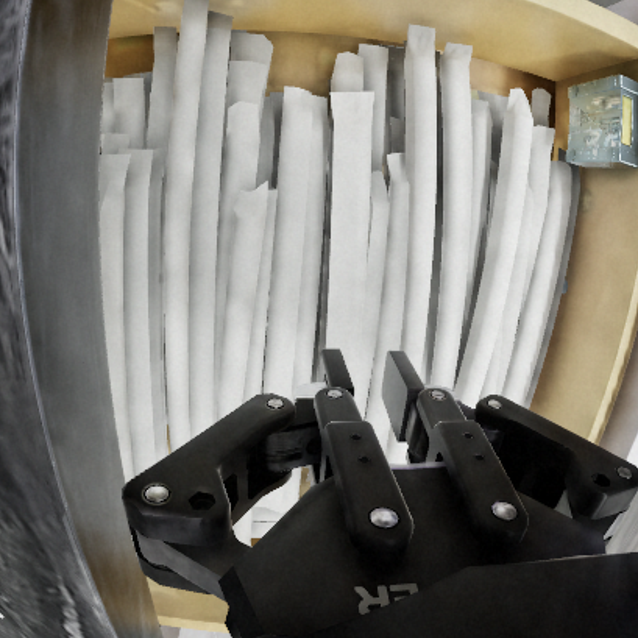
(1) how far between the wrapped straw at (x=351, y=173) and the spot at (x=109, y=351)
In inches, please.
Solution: Approx. 5.1 inches
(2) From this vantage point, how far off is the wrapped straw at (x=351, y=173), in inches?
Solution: Approx. 7.0 inches
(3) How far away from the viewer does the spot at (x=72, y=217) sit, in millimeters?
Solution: Approx. 87 millimeters
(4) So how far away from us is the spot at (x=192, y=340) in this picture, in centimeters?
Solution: Approx. 19.4 centimeters
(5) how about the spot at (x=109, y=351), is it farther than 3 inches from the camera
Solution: Yes
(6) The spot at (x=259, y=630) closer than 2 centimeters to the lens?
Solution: No
